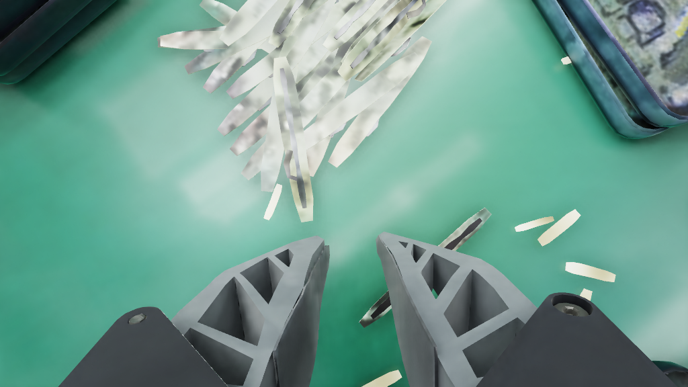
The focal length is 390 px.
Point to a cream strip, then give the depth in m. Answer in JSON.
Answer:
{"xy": [394, 377], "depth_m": 0.145}

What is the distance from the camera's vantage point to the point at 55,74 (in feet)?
0.552

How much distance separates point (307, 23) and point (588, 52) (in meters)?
0.112

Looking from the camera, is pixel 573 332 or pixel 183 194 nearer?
pixel 573 332

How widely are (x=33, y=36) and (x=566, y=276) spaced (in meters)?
0.224

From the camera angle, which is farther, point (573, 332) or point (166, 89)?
point (166, 89)

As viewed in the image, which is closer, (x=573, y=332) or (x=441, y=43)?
(x=573, y=332)

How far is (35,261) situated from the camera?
15.7 cm

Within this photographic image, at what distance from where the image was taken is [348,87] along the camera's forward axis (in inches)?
6.45

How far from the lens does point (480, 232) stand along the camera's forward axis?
0.154m

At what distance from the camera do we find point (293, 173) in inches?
5.91

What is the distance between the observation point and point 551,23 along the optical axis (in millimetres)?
161

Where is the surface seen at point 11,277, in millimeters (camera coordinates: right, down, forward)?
(-134, 34, 156)

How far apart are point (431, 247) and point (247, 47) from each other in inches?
4.48

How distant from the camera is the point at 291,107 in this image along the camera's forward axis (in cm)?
15.3

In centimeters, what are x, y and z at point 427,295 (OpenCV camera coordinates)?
(1.7, 2.0, 7.7)

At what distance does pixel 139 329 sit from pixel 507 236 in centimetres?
13.4

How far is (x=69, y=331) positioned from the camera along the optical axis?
0.153 m
